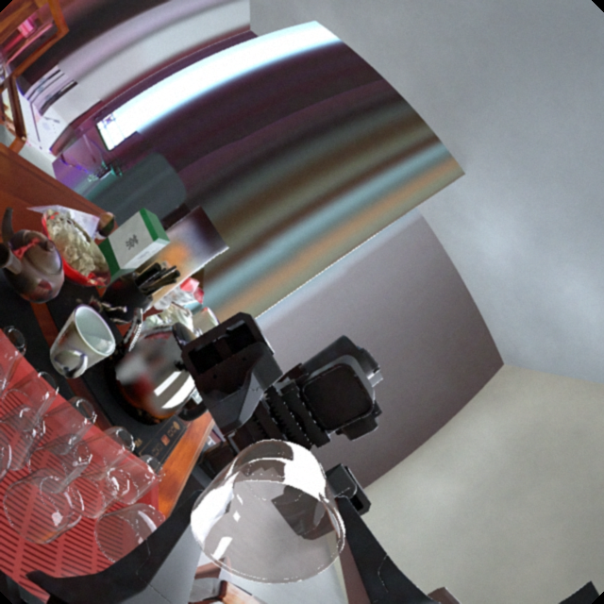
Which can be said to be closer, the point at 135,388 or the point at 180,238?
the point at 135,388

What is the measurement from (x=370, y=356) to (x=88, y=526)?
470 millimetres

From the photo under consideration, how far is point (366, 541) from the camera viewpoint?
7.0cm

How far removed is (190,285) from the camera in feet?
2.559

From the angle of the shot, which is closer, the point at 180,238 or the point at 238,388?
the point at 238,388

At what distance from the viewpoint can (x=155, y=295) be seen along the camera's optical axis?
700mm

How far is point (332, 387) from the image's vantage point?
0.710 ft

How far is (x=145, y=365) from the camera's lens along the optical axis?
14.85 inches

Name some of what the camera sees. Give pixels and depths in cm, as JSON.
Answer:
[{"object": "steel electric kettle", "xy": [148, 368], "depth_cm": 37.7}, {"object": "wooden chair", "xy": [22, 138], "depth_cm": 57.5}, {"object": "brown clay teapot", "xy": [38, 285], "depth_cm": 27.0}, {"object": "glass", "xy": [254, 506], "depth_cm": 10.8}]

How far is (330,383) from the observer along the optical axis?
0.711 ft

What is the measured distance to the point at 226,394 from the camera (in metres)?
0.181

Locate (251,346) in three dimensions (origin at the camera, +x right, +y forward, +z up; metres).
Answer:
(-0.034, 0.192, -0.030)

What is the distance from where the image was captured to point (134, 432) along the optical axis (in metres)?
0.362

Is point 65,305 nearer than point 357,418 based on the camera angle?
No

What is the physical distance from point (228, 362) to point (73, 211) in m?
0.570

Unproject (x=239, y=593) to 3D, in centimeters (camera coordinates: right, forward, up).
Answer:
(-12.9, 36.4, -59.7)

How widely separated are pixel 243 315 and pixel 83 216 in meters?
0.586

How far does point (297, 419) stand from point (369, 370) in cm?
10.4
